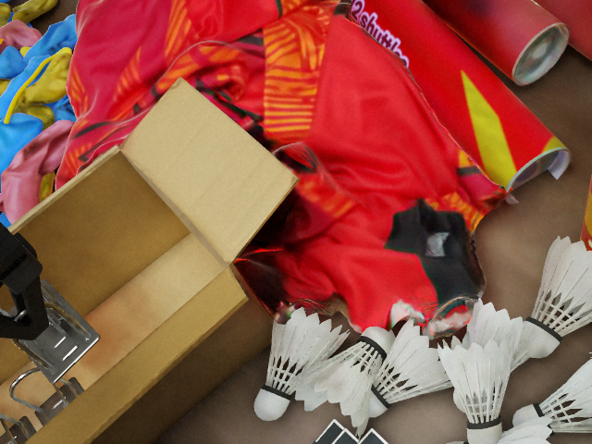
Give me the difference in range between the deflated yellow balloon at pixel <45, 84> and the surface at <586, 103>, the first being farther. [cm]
12.9 cm

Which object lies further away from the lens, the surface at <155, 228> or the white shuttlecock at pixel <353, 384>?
the surface at <155, 228>

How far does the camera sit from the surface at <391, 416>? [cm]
55.9 cm

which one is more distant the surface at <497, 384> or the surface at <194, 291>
the surface at <194, 291>

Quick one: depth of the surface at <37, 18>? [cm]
87.9 cm

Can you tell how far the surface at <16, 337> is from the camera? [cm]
45.4 cm

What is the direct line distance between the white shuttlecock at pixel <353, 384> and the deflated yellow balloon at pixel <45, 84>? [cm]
46.2 cm

